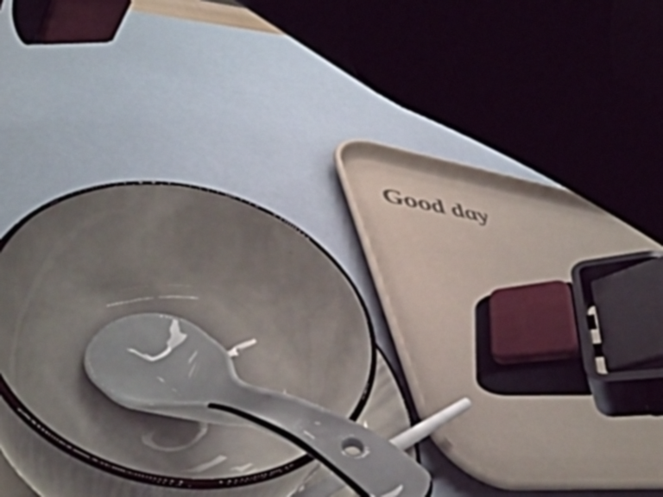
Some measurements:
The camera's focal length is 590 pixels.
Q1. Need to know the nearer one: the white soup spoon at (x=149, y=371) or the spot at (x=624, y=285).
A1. The spot at (x=624, y=285) is the nearer one.

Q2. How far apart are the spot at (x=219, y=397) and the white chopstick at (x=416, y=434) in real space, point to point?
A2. That's roughly 0.074 m.

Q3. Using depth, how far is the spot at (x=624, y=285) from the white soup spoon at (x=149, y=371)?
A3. It's about 0.156 m.

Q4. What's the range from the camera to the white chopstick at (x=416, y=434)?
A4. Its depth is about 0.216 m.

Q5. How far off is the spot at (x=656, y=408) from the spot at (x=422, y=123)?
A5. Straight line: 0.424 m.

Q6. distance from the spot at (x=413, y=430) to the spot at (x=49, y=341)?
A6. ~0.132 m

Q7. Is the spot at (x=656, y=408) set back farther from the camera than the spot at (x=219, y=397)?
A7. nope

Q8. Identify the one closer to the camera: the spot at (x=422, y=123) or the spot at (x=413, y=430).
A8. It looks like the spot at (x=413, y=430) is nearer.

